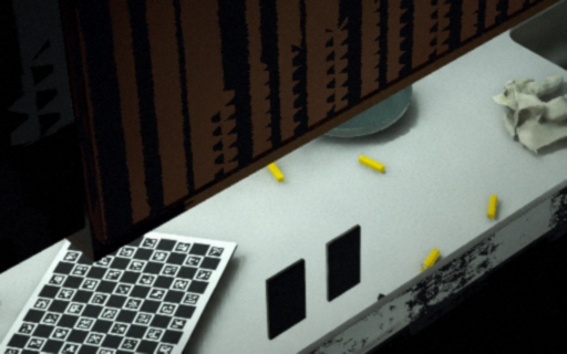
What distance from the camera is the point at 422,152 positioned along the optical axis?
2.976 metres

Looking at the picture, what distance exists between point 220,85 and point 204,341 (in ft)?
2.264

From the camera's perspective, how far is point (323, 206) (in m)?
2.863

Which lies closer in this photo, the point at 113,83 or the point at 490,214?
the point at 113,83

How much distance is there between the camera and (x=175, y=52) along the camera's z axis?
1.951 metres

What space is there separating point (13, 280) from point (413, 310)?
0.672m

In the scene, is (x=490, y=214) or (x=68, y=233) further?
(x=490, y=214)

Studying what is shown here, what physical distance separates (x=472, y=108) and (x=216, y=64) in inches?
45.26

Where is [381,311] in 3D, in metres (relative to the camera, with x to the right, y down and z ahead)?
(0.153, 0.210, 2.550)

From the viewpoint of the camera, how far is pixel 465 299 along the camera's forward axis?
8.891 feet

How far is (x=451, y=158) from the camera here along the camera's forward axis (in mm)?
2958

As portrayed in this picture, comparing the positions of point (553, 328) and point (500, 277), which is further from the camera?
point (553, 328)

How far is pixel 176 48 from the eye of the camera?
1.949 m

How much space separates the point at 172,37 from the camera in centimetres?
193.5

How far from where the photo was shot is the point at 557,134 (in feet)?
9.740

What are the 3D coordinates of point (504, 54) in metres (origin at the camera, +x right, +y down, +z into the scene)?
(0.434, -0.240, 3.209)

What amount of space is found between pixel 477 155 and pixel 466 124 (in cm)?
9.4
